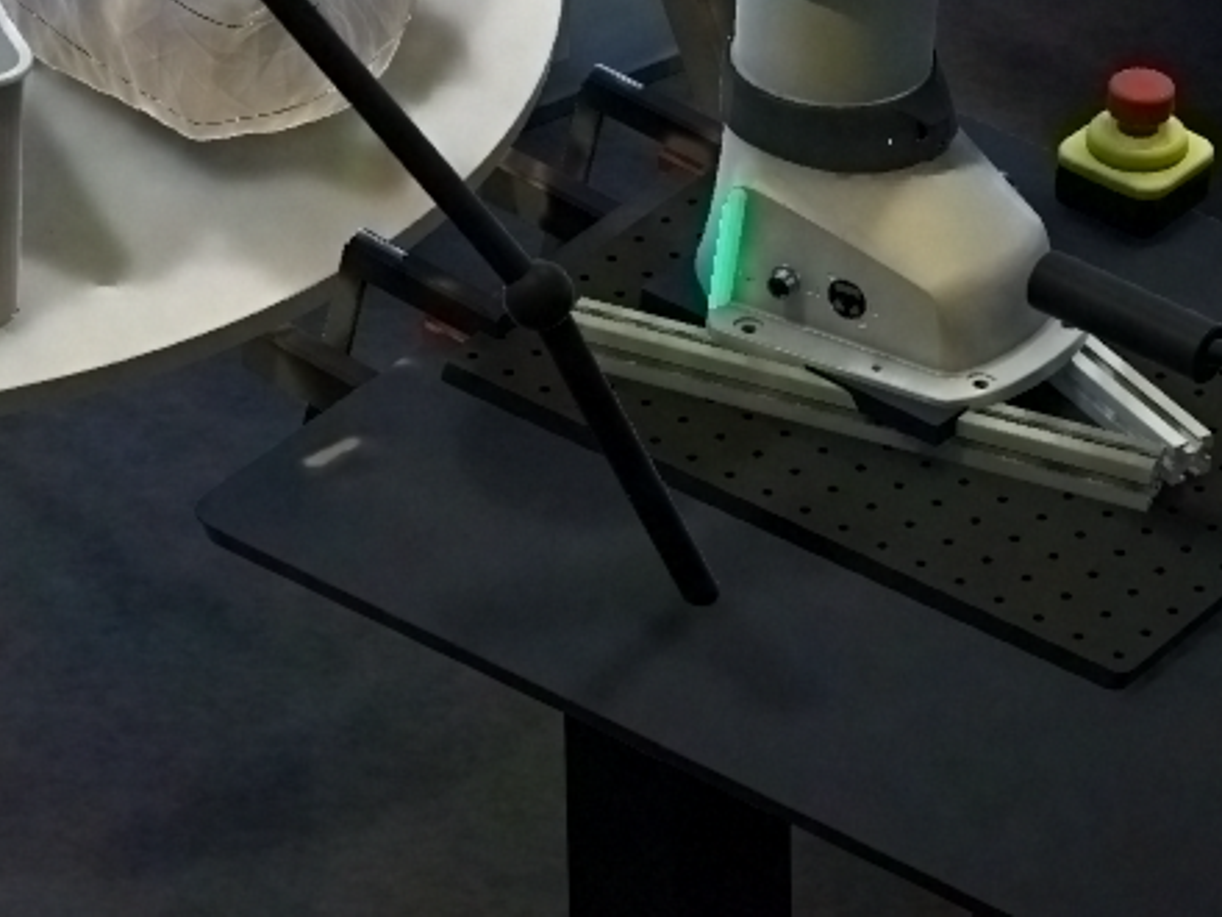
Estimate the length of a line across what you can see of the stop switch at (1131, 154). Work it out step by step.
True span: about 7.8 cm
Edge pixels: (1090, 122), (1197, 205)
Apparent span = sqrt((1197 - 1090)^2 + (205 - 122)^2) = 135 px
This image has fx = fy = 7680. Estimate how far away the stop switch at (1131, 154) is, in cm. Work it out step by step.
Depth = focal length * true span / apparent span = 7680 * 7.8 / 135 = 443.7 cm
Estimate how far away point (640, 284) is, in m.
4.270
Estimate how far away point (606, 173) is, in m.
5.828
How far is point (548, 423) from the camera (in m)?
4.168
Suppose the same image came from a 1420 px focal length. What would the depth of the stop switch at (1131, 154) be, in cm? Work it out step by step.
Depth = focal length * true span / apparent span = 1420 * 7.8 / 135 = 82.0 cm
